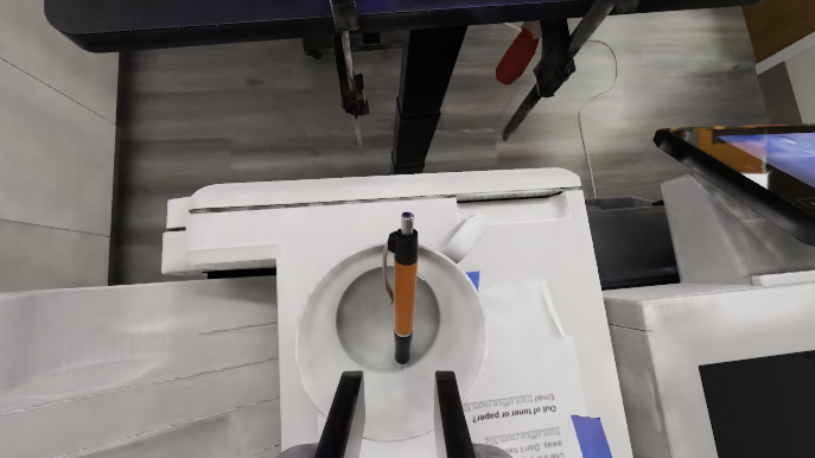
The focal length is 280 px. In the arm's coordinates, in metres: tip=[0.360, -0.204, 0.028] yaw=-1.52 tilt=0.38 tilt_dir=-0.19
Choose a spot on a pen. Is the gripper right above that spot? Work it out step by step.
Pen: at (405, 253)
Spot straight below the gripper: (388, 334)
Error right in the picture ≈ 0.004 m
Error up in the picture ≈ 0.054 m
Picture right, in the arm's axes = (cos(yaw), sin(yaw)) = (cos(-1.52), sin(-1.52)) = (0.051, -0.999)
Picture up, in the arm's axes = (-sin(yaw), cos(yaw)) = (0.999, 0.051)
Move = error right × picture right + error up × picture up = 0.004 × (0.051, -0.999) + 0.054 × (0.999, 0.051) = (0.054, -0.001) m
New position = tip + move = (0.360, -0.204) + (0.054, -0.001) = (0.414, -0.205) m
Length of the move = √(0.054² + (-0.001)²) = 0.054 m
Lined up (within 0.02 m)? 0.054 ≥ 0.02, so no
